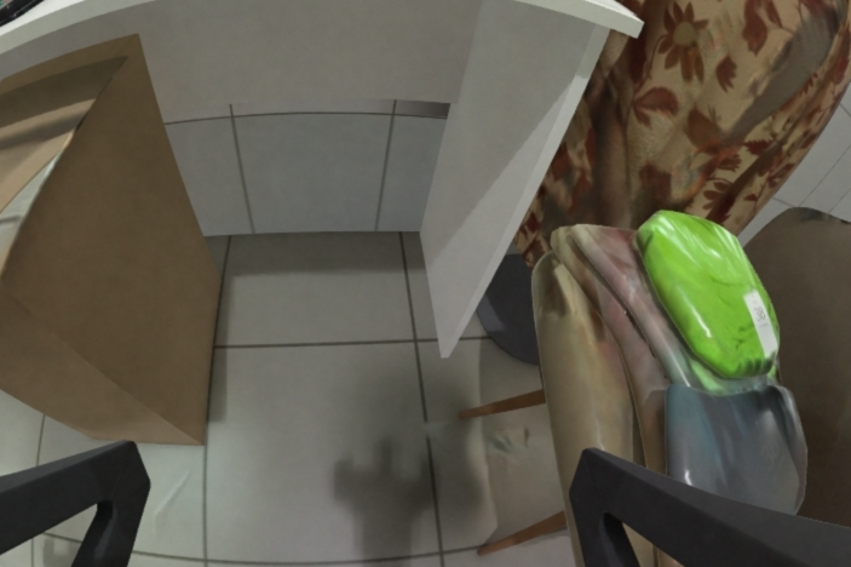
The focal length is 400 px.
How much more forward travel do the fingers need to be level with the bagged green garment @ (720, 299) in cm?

20.5

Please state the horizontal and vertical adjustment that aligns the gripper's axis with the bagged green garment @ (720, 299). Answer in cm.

31.5 to the right and 2.0 down

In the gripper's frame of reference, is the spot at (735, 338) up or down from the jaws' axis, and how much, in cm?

4.7 down

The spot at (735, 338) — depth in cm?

26.0

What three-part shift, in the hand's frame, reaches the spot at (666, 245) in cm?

26.3 to the right, 1.9 up and 24.2 forward

